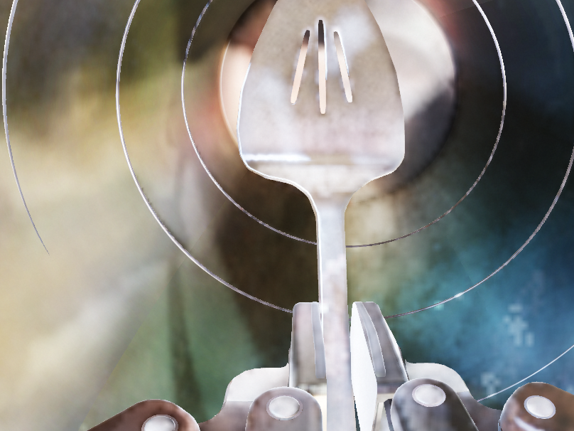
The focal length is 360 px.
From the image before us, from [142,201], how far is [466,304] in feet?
0.533

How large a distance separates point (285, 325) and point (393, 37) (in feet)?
0.602

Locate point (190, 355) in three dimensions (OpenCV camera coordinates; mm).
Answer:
(-41, 58, 139)

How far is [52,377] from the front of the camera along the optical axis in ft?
0.305

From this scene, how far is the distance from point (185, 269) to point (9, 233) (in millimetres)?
85

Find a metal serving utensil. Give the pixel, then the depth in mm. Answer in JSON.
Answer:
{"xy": [376, 135], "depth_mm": 127}

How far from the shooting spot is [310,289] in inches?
7.59

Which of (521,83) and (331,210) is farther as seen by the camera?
(521,83)

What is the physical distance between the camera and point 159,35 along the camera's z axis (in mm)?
146

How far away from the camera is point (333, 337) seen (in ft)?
0.314

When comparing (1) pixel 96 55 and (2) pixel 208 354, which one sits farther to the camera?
(2) pixel 208 354

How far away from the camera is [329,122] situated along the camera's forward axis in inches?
5.02

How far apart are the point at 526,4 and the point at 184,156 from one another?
188mm

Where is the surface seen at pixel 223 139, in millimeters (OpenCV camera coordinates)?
(-42, -50, 231)

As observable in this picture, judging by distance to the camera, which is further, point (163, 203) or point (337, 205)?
point (163, 203)

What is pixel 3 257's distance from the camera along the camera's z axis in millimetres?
89

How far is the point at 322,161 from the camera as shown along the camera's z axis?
0.126 m

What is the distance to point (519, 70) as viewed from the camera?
145 millimetres
